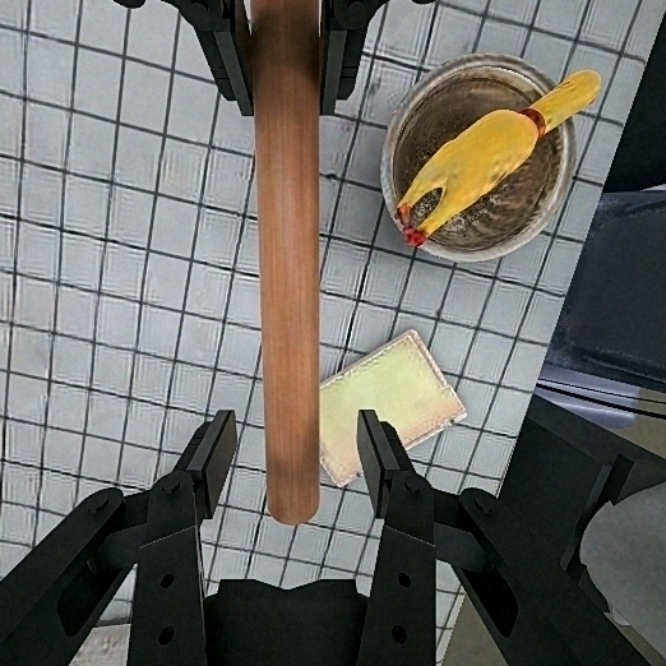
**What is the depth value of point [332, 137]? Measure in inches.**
8.7

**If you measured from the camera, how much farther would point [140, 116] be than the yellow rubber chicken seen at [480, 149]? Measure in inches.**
1.4

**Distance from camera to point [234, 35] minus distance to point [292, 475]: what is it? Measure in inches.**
-1.8

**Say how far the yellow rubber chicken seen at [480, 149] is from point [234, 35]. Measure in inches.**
5.7

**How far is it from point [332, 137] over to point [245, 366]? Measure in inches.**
8.4

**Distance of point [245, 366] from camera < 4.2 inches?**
no

